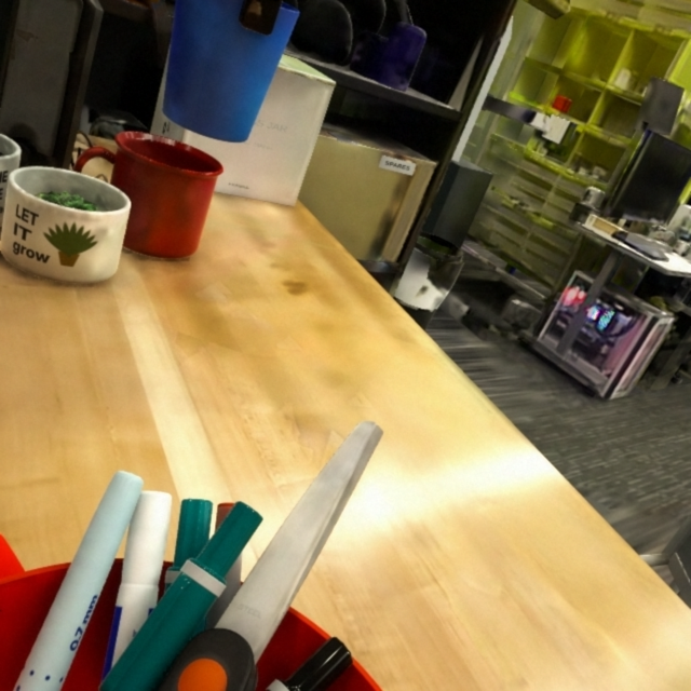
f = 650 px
**Question:** Tell me the distance from the viewpoint to the blue plastic cup at pixel [209, 32]. Round it. Use a full sentence.
**Answer:** The camera's distance to the blue plastic cup at pixel [209, 32] comes out to 16 in.

**Question:** Need depth of the pale blue marker at pixel [80, 608] from the camera. Round it. Use a full sentence.
**Answer:** The pale blue marker at pixel [80, 608] is at a depth of 6 in.

**Question:** Compute the depth of the scissors at pixel [225, 646] in camera coordinates. Round it. Use a full sentence.
**Answer:** Relative to the camera, the scissors at pixel [225, 646] sit at a depth of 6 in.

**Question:** Looking at this photo, what's the depth of the red mug at pixel [164, 213]? Round it. Use a full sentence.
**Answer:** Judging by eye, the red mug at pixel [164, 213] is 21 in from the camera.

**Question:** Please tell me the depth of the white pot at pixel [44, 212] as seen from the camera. Round it. Use a full sentence.
**Answer:** The z-distance from the camera to the white pot at pixel [44, 212] is 17 in.

